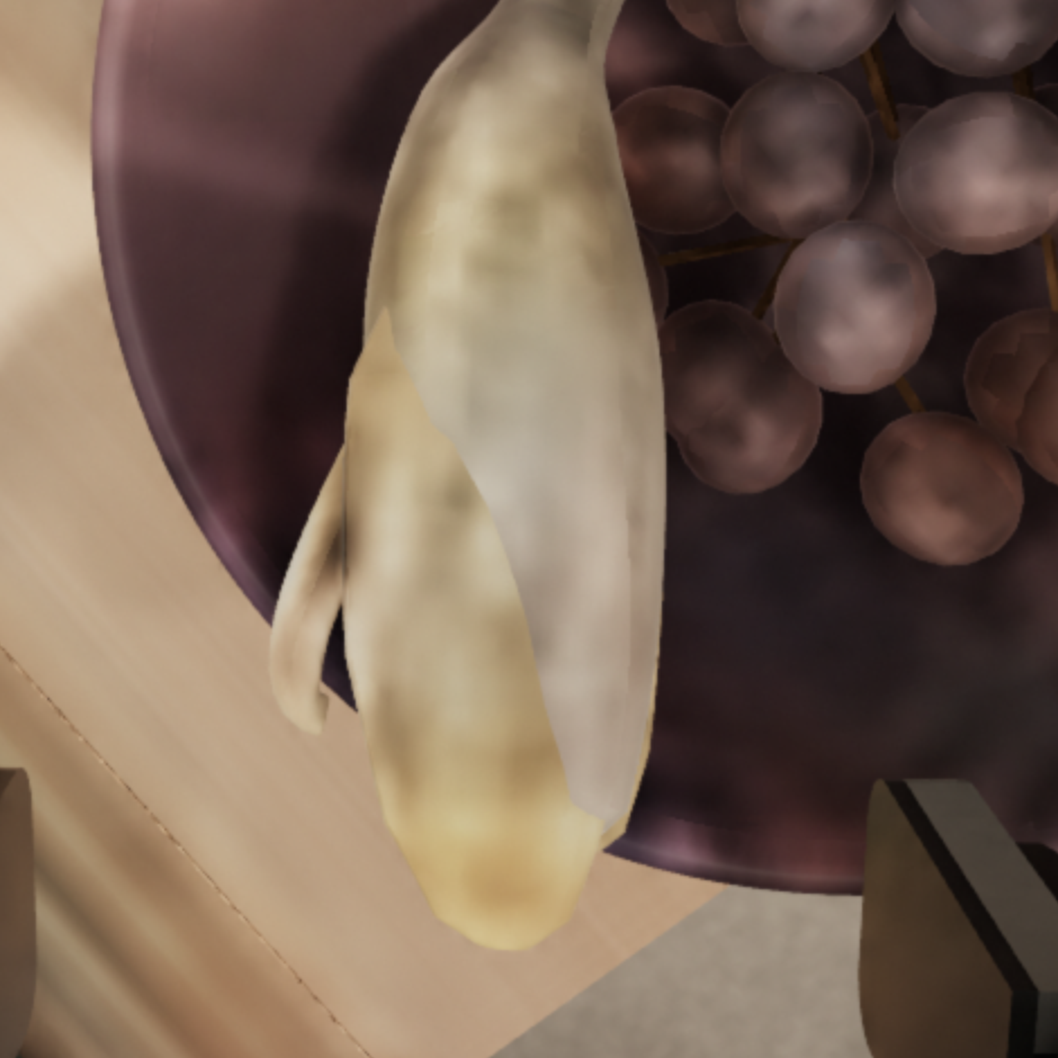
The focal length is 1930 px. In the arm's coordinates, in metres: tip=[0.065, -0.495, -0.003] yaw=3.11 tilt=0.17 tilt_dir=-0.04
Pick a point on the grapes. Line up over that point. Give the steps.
Grapes: at (1002, 160)
Spot straight below the gripper: (522, 704)
Error right in the image ≈ 0.047 m
Error up in the image ≈ 0.054 m
Image right, in the arm's axes = (cos(yaw), sin(yaw)) = (cos(3.11), sin(3.11)) = (-1.000, 0.032)
Image up, in the arm's axes = (-sin(yaw), cos(yaw)) = (-0.032, -1.000)
Move = error right × image right + error up × image up = 0.047 × (-1.000, 0.032) + 0.054 × (-0.032, -1.000) = (-0.049, -0.052) m
Goal = tip + move = (0.065, -0.495) + (-0.049, -0.052) = (0.016, -0.547) m
Length of the move = √((-0.049)² + (-0.052)²) = 0.071 m
Lined up already (within 0.02 m)? 0.071 ≥ 0.02, so no
